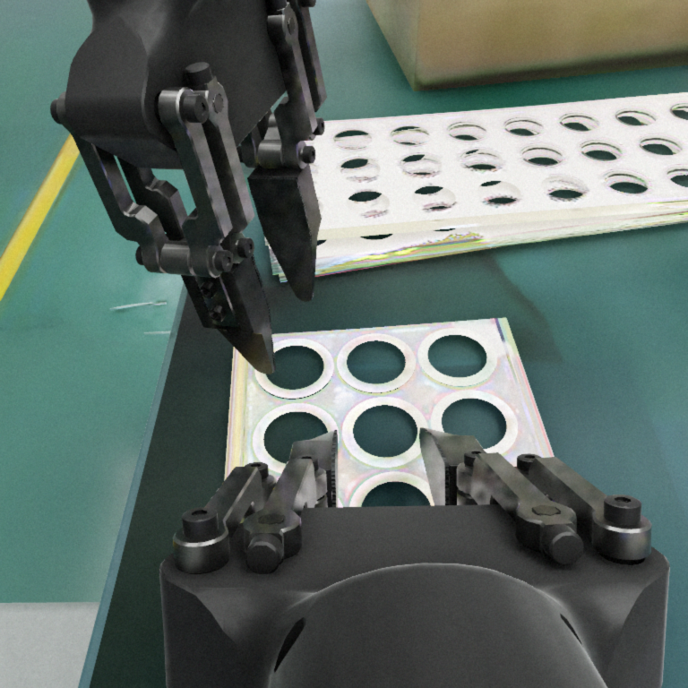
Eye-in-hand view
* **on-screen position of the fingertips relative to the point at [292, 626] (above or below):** Above
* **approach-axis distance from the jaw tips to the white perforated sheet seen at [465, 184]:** 13.9 cm
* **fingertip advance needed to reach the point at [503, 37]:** 23.0 cm
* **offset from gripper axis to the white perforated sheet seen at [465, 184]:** Right by 5.5 cm; up by 10.2 cm
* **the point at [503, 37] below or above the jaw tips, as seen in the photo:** Above
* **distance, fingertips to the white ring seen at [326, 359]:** 5.3 cm
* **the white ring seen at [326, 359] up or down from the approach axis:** Up
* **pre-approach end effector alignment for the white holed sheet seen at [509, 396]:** Right by 5.4 cm; up by 0.9 cm
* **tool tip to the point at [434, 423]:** 2.8 cm
